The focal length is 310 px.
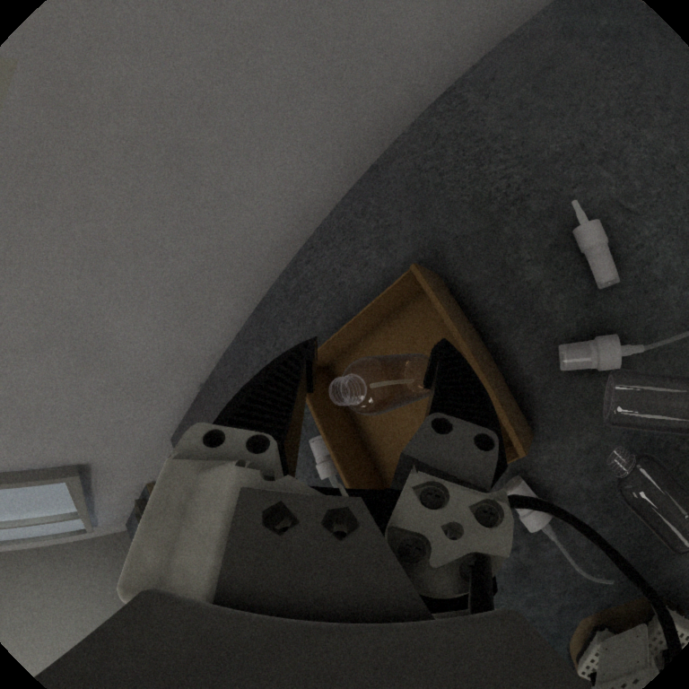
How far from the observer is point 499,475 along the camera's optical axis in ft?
0.218

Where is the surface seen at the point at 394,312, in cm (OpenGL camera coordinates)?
(4.4, 2.8, -27.5)

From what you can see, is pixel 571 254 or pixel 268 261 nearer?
pixel 571 254

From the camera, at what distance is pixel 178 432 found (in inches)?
24.05

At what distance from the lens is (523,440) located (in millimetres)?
170

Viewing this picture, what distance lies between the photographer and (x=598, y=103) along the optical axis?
5.64 inches

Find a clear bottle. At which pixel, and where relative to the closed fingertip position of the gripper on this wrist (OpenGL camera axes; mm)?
(646,396), offset (172, -32, -1)

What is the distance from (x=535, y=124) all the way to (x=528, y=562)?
1.218 feet

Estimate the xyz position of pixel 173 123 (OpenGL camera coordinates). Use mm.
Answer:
(-124, 160, -164)

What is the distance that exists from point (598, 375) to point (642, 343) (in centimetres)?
4.2

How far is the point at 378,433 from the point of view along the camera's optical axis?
0.286 metres

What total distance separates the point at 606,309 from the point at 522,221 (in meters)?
0.093

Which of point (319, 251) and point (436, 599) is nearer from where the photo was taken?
point (436, 599)

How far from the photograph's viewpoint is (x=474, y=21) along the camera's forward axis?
0.527 feet

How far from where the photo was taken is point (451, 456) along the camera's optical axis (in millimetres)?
65

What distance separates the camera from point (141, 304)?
0.294 m

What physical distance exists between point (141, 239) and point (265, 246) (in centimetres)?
13.5

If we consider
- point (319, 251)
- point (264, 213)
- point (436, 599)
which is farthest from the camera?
point (319, 251)
